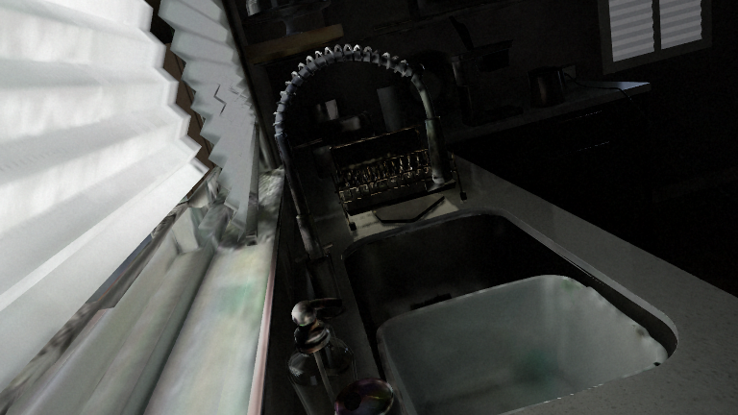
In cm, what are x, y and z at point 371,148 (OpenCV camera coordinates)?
(0.8, -19.6, 155.9)

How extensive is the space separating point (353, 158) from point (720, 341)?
114.4 cm

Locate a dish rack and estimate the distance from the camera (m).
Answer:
(392, 193), 1.355 m

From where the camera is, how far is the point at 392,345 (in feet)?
2.76

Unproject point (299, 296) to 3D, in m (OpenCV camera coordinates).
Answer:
(-0.142, 0.182, 0.960)

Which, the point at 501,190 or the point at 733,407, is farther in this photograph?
the point at 501,190

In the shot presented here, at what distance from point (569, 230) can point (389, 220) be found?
449 millimetres

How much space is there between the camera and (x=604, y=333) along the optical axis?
75.3 centimetres

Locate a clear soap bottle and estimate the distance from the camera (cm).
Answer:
(318, 371), 49.6 cm

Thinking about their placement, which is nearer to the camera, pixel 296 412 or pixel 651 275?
pixel 296 412

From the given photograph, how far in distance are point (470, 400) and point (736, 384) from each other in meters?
0.46

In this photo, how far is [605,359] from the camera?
0.76 metres

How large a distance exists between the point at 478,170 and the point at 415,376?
80.9 centimetres

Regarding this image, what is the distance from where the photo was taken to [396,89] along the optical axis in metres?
1.75

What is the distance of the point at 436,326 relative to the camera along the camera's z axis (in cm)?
86.8

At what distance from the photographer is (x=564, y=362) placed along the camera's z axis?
2.905 feet

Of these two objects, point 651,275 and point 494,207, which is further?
point 494,207

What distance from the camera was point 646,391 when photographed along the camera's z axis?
53.0cm

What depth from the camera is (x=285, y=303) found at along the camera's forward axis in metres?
0.83
